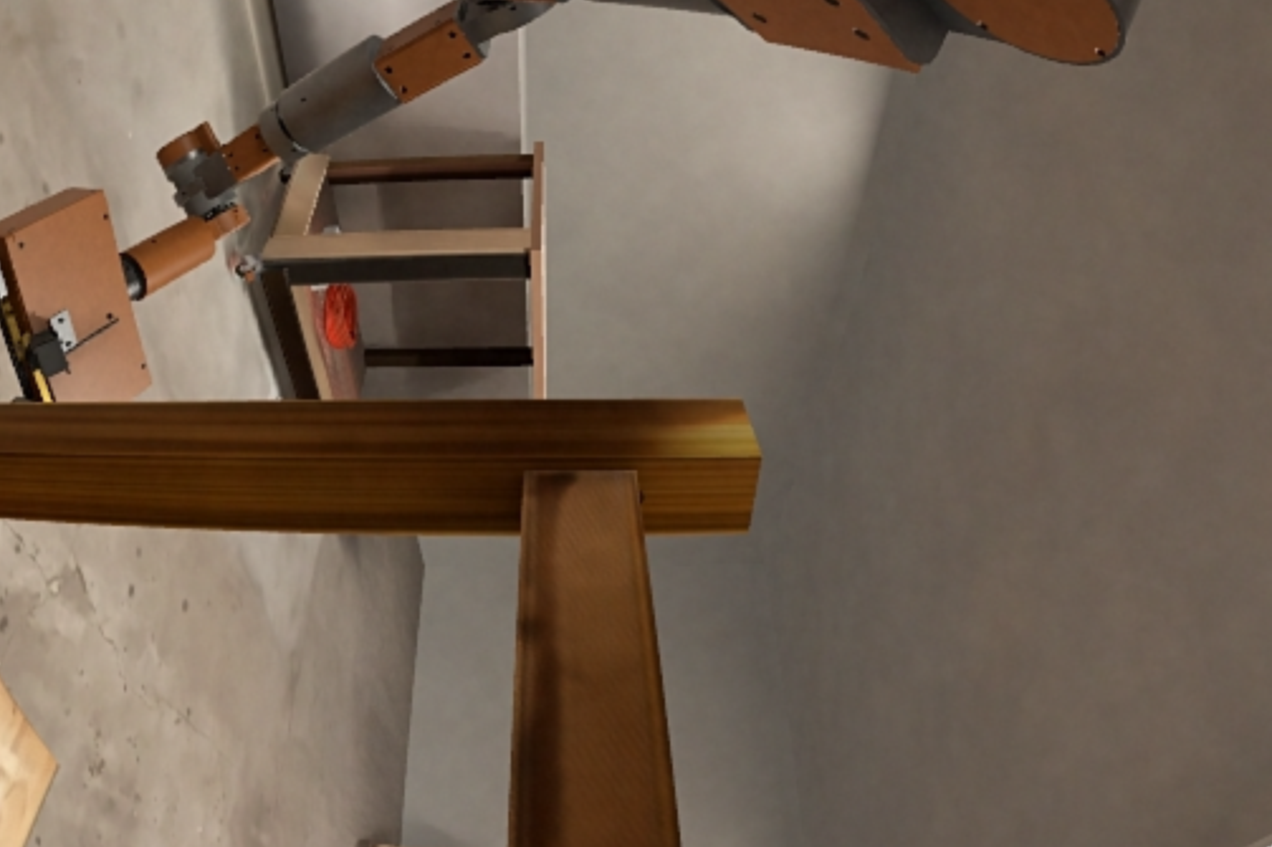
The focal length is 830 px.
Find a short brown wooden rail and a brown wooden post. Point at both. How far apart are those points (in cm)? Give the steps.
Short brown wooden rail: at (595, 623), depth ≈ 26.3 cm
Brown wooden post: at (433, 476), depth ≈ 33.5 cm
Difference in the image plane ≈ 7.6 cm
Depth difference = 33.5 - 26.3 = 7.2 cm
Straight-line distance = sqrt(difference in the image plane^2 + depth difference^2) = sqrt(7.6^2 + 7.2^2) = 10.5 cm
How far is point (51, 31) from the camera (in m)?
1.183
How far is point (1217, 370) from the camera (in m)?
1.400
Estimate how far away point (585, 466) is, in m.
0.332
